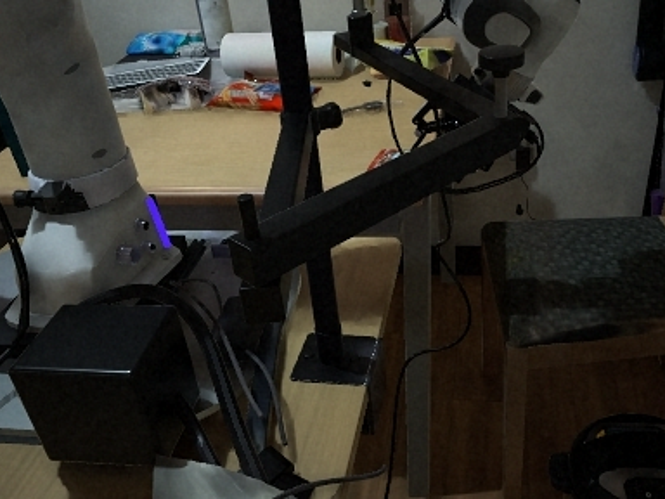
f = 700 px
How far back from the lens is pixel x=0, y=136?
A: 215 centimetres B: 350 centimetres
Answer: A: 215 centimetres
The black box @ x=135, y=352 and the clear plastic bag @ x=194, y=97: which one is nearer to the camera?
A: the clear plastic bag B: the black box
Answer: B: the black box
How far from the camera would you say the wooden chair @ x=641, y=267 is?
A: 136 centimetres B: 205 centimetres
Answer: A: 136 centimetres
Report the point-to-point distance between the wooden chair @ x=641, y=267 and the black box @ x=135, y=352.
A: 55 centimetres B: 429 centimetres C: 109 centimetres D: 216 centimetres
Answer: C: 109 centimetres
